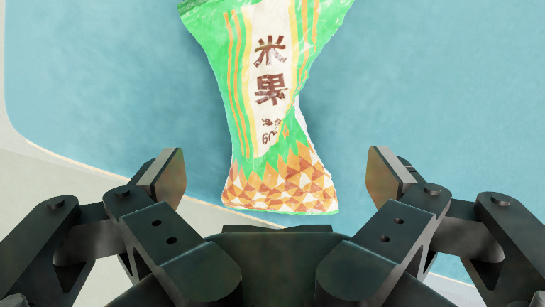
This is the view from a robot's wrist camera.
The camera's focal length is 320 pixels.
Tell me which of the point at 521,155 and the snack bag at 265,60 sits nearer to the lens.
snack bag at 265,60
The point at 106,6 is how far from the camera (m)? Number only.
0.234
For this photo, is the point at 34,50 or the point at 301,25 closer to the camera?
point at 301,25
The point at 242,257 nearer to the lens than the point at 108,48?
yes
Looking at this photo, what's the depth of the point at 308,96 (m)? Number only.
0.260
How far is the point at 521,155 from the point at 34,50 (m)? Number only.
0.405
